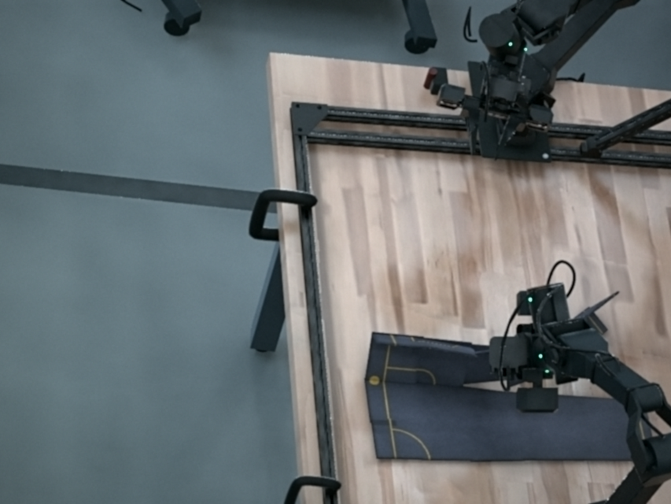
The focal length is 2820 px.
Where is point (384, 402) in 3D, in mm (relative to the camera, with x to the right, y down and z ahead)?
(77, 237, 4458)

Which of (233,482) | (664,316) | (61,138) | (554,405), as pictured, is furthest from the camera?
(61,138)

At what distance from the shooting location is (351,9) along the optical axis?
608.4 cm

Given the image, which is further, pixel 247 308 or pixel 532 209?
pixel 247 308

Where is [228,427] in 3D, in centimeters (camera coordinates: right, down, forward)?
(-20.2, 33.0, 532.5)

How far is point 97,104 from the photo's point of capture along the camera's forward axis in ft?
18.93

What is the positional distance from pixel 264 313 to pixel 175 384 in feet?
0.71

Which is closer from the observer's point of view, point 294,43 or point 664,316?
point 664,316

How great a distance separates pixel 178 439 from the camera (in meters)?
5.29

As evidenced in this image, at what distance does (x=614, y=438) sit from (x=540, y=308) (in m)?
0.43

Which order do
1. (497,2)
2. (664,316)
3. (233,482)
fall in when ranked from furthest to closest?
(497,2)
(233,482)
(664,316)

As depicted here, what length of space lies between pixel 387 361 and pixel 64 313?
1123 millimetres

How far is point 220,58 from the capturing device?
5917 millimetres

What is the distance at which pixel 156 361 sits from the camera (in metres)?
5.39

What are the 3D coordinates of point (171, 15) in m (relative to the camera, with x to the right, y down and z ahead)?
(-0.344, -0.494, 5.897)

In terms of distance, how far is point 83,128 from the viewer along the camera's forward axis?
5720 mm

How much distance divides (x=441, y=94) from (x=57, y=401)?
1152mm

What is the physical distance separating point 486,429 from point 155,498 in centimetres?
94.0

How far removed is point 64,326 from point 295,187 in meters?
0.86

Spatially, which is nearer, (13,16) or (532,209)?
(532,209)

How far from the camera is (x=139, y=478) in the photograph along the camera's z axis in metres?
5.21

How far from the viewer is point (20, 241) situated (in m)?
5.51

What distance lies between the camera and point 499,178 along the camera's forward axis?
481.4cm
